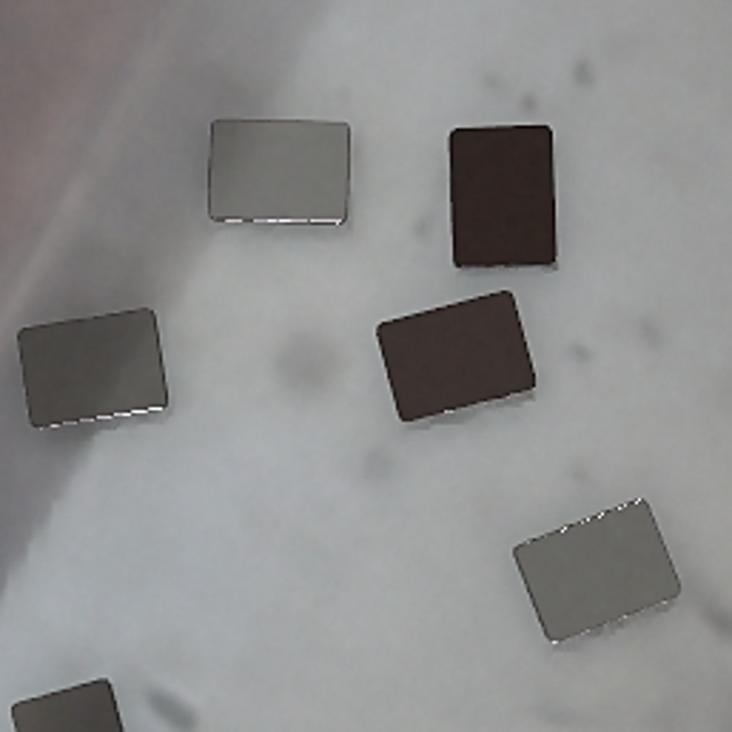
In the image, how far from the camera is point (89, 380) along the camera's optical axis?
195mm

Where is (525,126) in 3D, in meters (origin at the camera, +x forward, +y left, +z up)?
(0.201, -0.021, 0.031)

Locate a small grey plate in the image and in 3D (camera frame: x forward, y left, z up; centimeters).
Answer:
(249,166), at (19.9, 1.6, 2.6)

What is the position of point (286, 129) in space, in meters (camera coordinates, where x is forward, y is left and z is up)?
(0.200, 0.011, 0.031)

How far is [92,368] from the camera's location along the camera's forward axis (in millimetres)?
195

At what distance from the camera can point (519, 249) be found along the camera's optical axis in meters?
0.199

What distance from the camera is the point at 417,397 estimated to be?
0.196m

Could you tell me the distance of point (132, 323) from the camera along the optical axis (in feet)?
0.642

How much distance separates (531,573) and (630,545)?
0.044 ft

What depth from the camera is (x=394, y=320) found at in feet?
0.647

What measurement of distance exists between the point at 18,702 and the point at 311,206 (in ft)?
0.248

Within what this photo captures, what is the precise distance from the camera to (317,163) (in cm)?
19.9

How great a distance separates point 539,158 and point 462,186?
0.011m

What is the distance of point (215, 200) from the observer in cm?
19.8
